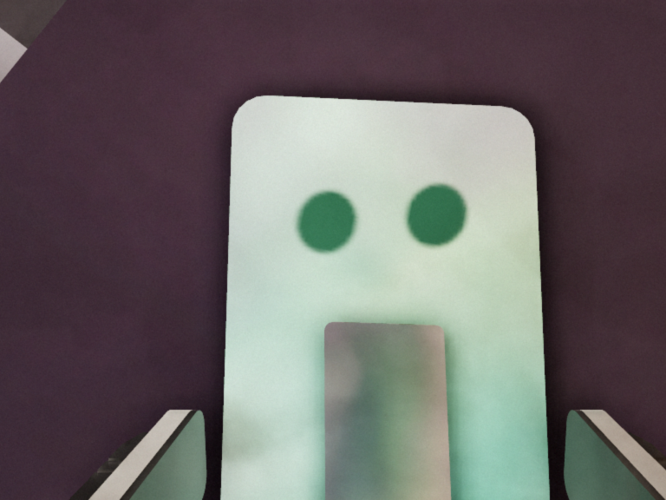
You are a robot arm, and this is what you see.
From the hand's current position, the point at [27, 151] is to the left.
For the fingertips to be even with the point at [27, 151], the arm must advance 3.2 cm.
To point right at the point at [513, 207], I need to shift 3.4 cm right and 5.5 cm up.
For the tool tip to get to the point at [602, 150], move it 6.5 cm right, 7.1 cm up and 3.3 cm forward.
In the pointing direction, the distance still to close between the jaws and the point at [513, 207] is 1.6 cm.
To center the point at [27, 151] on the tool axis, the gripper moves 10.4 cm left and 7.1 cm up.
